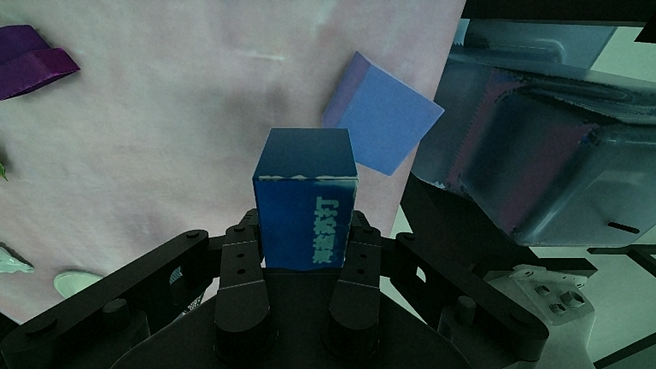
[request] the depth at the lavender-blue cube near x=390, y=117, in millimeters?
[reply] 178 millimetres
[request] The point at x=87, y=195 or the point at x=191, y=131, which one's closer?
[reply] the point at x=191, y=131
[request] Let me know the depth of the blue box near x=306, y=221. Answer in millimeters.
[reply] 112 millimetres
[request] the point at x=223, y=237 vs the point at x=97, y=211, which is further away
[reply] the point at x=97, y=211
